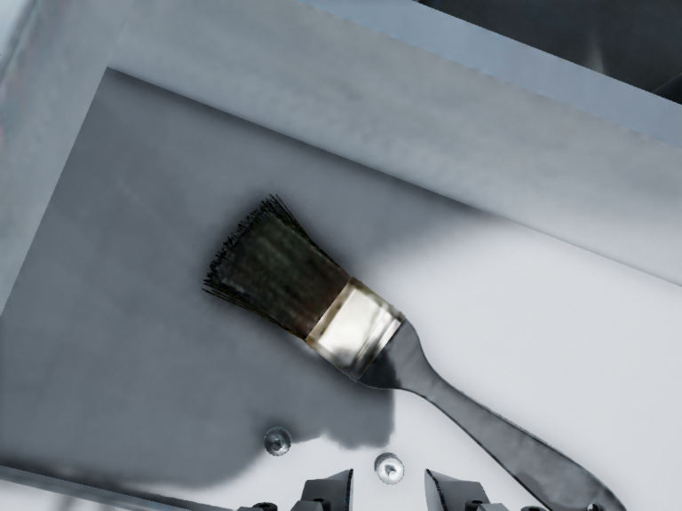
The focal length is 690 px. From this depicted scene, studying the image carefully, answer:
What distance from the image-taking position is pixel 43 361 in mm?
278

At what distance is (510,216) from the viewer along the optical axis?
28.4 cm

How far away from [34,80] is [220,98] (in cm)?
16.7

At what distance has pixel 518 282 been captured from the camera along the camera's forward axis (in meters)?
0.289

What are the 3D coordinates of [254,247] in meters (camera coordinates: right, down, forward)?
(-0.035, -0.003, 0.275)

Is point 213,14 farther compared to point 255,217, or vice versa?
point 255,217

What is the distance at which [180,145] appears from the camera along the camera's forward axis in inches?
11.31

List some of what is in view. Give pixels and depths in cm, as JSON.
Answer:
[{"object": "black handled paint brush", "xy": [345, 323], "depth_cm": 27.4}]

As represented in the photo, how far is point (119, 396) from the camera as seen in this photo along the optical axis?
0.278 metres

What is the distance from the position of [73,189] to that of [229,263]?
0.073 metres

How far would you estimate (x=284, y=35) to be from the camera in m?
0.182

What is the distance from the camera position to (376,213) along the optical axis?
0.947ft

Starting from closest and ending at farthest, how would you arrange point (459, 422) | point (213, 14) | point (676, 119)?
point (676, 119), point (213, 14), point (459, 422)

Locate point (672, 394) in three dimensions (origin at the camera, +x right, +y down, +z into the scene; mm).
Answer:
(139, 58, 288)

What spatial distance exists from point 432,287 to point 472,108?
0.117 m

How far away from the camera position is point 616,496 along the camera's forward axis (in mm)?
275

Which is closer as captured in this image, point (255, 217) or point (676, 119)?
point (676, 119)
